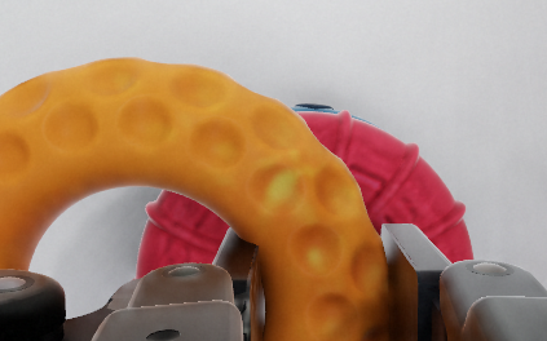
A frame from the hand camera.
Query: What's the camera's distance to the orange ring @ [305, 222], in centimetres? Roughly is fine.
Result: 10 cm
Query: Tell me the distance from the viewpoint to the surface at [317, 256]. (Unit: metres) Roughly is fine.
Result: 0.10 m
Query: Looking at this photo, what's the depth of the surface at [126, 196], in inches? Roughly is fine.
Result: 9 in
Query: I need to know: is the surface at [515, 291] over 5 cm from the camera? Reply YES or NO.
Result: YES
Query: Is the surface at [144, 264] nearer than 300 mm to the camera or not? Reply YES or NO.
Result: YES
